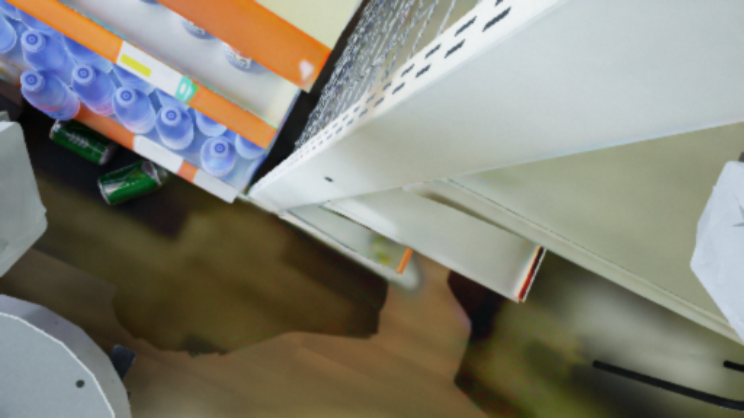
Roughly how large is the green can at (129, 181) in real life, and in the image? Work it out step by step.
Physical span: about 11.1 cm
Edge pixels: (101, 192), (156, 172)
Apparent span = sqrt((156 - 101)^2 + (192 - 172)^2) = 59 px
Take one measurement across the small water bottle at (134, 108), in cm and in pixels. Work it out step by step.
Physical span: about 5.9 cm
Edge pixels: (118, 117), (150, 101)
Apparent span = sqrt((150 - 118)^2 + (117 - 101)^2) = 36 px
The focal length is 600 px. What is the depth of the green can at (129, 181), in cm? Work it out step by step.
Distance from the camera = focal length * physical span / apparent span = 600 * 11.1 / 59 = 112.9 cm
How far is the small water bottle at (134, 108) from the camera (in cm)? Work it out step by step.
Distance from the camera = focal length * physical span / apparent span = 600 * 5.9 / 36 = 98.3 cm
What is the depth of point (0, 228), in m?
0.068
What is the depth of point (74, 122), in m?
1.200
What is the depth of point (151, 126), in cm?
115.3
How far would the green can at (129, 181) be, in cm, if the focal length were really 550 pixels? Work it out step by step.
Distance from the camera = focal length * physical span / apparent span = 550 * 11.1 / 59 = 103.5 cm
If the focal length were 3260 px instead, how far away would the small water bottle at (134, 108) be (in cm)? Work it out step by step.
Distance from the camera = focal length * physical span / apparent span = 3260 * 5.9 / 36 = 534.3 cm
